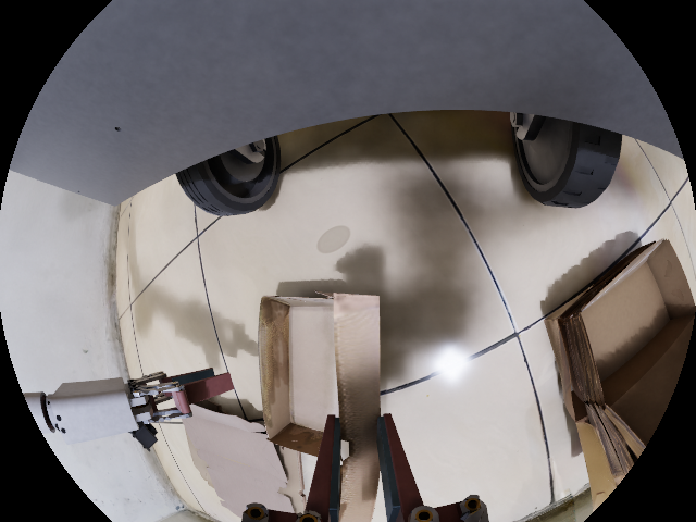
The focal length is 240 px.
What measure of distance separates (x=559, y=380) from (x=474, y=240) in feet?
0.672

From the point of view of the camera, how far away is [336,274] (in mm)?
297

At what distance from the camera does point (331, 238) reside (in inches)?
12.09

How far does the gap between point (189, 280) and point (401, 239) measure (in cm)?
39.2

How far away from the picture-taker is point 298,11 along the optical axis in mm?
38

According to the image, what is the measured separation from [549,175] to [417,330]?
21.1 cm

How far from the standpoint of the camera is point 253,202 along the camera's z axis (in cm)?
28.7

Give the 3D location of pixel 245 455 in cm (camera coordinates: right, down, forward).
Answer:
(-17.2, 32.5, 28.8)

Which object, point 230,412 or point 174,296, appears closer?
point 230,412

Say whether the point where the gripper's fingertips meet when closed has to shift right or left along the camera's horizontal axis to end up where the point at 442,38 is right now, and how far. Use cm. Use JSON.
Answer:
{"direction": "right", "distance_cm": 1.9}

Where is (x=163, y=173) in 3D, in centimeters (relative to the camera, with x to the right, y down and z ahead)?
(-12.8, -6.1, 12.6)

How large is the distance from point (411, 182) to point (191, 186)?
0.256m

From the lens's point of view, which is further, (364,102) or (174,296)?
(174,296)

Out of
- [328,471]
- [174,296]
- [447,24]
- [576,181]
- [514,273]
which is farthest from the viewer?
[174,296]

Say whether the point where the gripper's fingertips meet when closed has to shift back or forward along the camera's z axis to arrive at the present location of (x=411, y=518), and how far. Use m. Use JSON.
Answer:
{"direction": "back", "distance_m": 0.067}

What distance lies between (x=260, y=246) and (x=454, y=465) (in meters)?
0.407

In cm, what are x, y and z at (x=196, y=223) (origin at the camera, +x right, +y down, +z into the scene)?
(-30.4, -7.5, 41.6)

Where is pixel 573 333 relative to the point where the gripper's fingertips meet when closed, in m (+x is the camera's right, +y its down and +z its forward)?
(0.209, -0.026, 0.040)

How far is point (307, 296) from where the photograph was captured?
1.003 feet

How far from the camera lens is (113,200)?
16.6 cm

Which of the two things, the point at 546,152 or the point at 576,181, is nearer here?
the point at 576,181

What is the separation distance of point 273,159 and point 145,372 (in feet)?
2.089

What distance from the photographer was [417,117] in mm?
293

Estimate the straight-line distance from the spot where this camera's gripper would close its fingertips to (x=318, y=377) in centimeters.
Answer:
16.6

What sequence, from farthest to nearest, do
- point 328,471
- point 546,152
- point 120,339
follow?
point 120,339, point 546,152, point 328,471

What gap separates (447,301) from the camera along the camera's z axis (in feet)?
0.814

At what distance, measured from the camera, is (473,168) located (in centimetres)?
25.8
